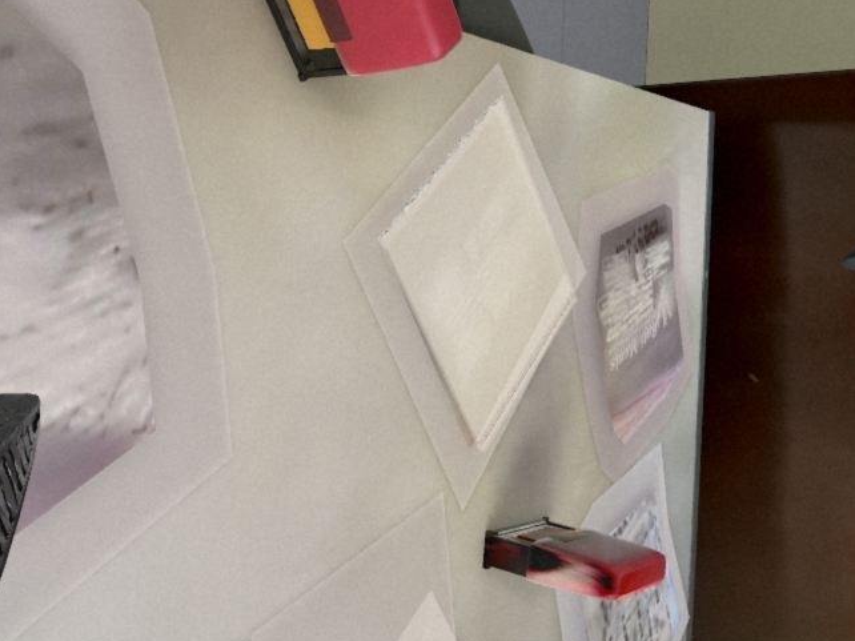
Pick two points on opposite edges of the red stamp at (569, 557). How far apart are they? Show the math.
Physical span ≈ 11.1 cm
Endpoints: (484, 533), (658, 583)
Span in the image = √((658 - 484)² + (583 - 533)²) = 181 px
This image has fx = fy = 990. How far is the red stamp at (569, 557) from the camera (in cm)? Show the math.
Distance = focal length × physical span / span in the image = 990 × 11.1 / 181 = 60.7 cm
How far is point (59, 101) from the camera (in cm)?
38.6
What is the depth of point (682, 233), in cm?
86.8
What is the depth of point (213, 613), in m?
0.464
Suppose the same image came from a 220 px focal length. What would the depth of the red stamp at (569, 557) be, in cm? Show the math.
Distance = focal length × physical span / span in the image = 220 × 11.1 / 181 = 13.5 cm
